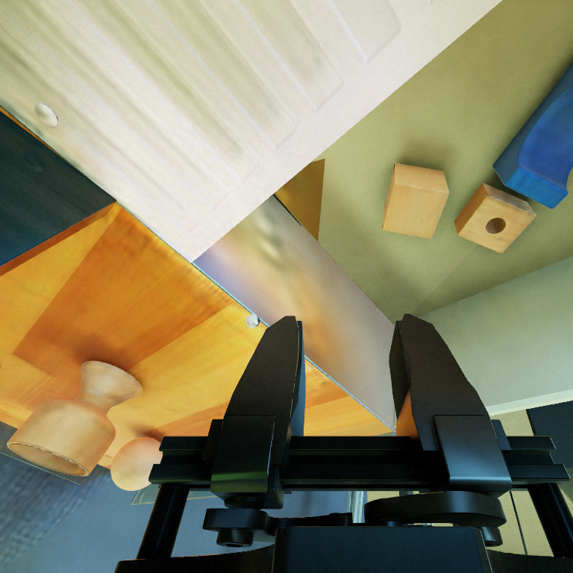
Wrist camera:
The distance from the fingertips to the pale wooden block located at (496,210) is 12.3 cm.
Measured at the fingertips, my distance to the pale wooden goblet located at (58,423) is 18.6 cm.
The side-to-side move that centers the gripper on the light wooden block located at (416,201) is 4.0 cm to the right.
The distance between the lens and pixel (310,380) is 18.5 cm.
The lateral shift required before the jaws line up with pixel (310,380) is 1.8 cm to the left.
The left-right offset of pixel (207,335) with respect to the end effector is 7.4 cm to the left.
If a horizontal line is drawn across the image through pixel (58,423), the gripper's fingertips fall above it.
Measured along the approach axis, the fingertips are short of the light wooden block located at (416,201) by 8.2 cm.
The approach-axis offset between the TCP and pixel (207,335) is 3.6 cm.
